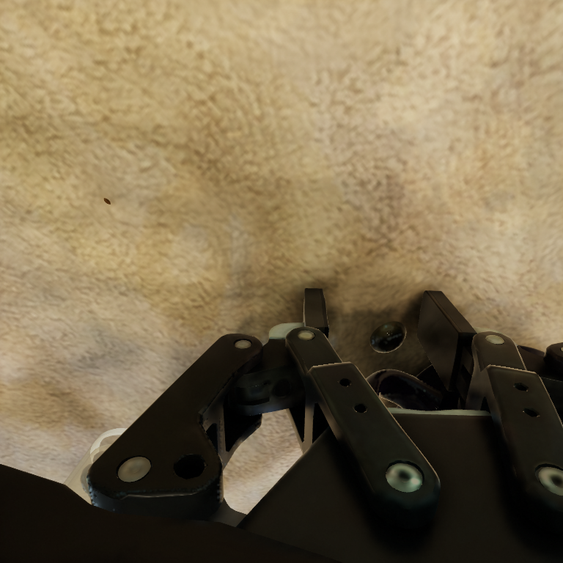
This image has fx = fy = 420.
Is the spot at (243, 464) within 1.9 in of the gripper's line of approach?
no
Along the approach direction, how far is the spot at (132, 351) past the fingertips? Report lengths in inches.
approx. 0.2 in
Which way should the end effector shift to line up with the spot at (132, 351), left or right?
left
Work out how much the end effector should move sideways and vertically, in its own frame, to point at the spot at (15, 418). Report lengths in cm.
left: 16.8 cm, then down: 6.7 cm
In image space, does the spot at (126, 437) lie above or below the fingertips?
below
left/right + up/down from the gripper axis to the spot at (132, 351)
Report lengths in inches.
left: 4.0 in, then down: 0.9 in
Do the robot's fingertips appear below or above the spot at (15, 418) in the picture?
above
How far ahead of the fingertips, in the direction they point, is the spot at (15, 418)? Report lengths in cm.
approx. 1.1 cm
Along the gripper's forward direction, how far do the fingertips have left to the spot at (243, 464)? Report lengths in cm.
approx. 1.2 cm
